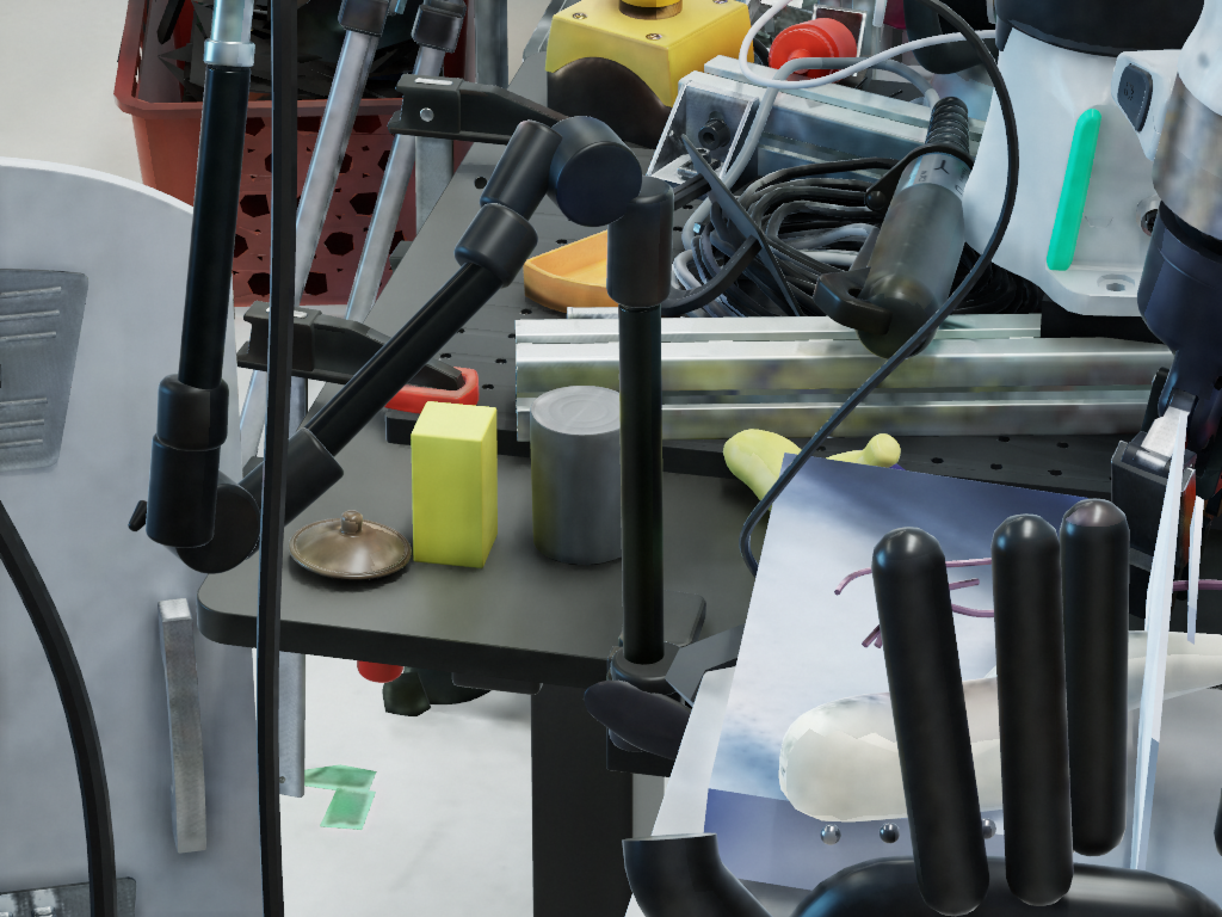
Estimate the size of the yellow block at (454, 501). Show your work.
True span ≈ 6.7 cm
Opposite edges: (454, 403), (454, 565)
Span in pixels = 565 − 403 = 162 px
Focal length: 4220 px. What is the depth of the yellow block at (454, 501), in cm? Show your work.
Depth = focal length × true span / span in pixels = 4220 × 6.7 / 162 = 174.5 cm
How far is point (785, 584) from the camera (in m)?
1.438
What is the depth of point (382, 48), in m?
3.553
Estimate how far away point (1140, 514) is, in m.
1.614
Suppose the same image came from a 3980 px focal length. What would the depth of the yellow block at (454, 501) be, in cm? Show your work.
Depth = focal length × true span / span in pixels = 3980 × 6.7 / 162 = 164.6 cm
